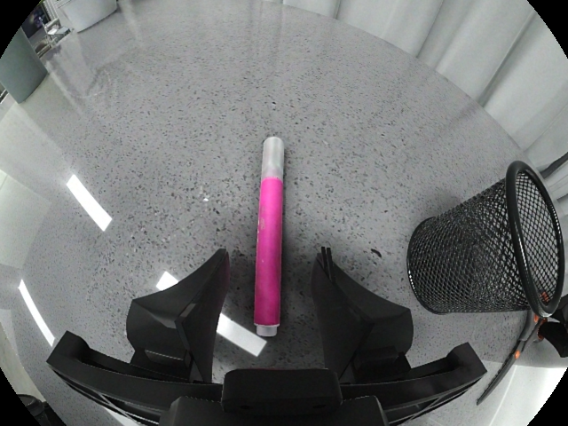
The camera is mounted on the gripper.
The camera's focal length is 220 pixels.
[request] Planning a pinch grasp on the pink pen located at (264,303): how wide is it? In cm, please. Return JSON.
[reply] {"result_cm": 1.5}
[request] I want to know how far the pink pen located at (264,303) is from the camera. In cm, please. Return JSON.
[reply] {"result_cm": 11.7}
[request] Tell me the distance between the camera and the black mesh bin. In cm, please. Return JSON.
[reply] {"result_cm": 11.8}
